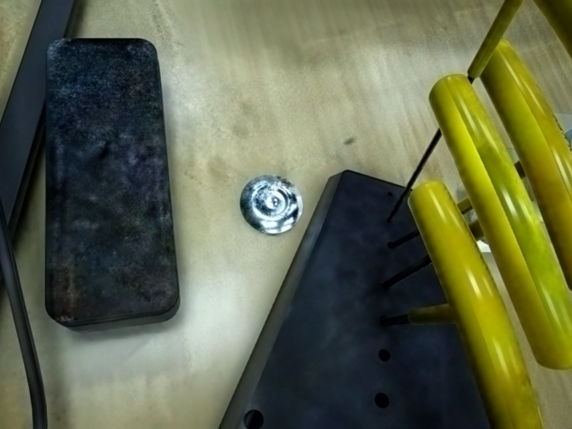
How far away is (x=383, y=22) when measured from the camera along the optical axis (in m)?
0.295

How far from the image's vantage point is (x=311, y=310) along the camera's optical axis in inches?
7.73

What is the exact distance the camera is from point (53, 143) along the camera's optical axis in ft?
0.655

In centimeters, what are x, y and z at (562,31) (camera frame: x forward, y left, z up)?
(9.7, -5.7, 3.8)

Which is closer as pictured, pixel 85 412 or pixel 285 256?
pixel 85 412

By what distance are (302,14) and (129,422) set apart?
234 millimetres

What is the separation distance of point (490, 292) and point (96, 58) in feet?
0.624

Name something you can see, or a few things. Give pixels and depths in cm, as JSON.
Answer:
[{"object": "yellow hex key", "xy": [490, 335], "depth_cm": 11.3}, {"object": "black rounded slab", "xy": [119, 163], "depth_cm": 20.1}, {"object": "shiny silver disc", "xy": [260, 202], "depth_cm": 23.5}]

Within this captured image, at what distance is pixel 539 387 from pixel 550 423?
0.053 feet

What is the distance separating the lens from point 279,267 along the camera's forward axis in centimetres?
22.8

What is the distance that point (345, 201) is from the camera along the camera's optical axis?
229mm

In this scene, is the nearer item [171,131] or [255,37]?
[171,131]

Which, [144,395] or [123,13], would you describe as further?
[123,13]

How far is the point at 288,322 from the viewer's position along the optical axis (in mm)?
192

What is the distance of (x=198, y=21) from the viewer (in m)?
0.271

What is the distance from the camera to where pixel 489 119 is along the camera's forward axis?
0.396ft

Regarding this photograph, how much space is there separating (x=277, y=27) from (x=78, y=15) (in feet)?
0.351

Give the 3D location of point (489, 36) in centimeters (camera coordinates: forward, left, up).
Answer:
(12.1, -5.2, 4.5)
